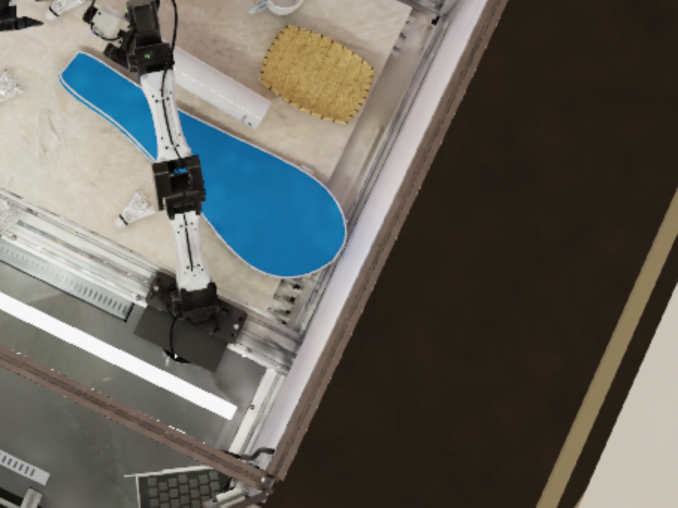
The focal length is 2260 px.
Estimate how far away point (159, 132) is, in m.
4.220
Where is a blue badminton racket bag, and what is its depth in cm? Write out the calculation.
Position in the image: (256, 224)
Endpoints: (228, 249), (272, 153)
Span in pixels = √((272 - 228)² + (249 - 153)²) = 106 px
Physical span ≈ 21.3 cm
Distance = focal length · physical span / span in pixels = 2260 · 21.3 / 106 = 454.1 cm
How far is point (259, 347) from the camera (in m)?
4.543
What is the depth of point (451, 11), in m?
4.604
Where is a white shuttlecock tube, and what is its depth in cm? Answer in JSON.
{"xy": [247, 105], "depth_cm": 450.8}
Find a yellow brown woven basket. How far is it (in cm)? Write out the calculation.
Position in the image: (342, 102)
Endpoints: (267, 50), (364, 98)
Span in pixels = √((364 - 267)² + (98 - 50)²) = 108 px
Physical span ≈ 21.9 cm
Distance = focal length · physical span / span in pixels = 2260 · 21.9 / 108 = 458.3 cm
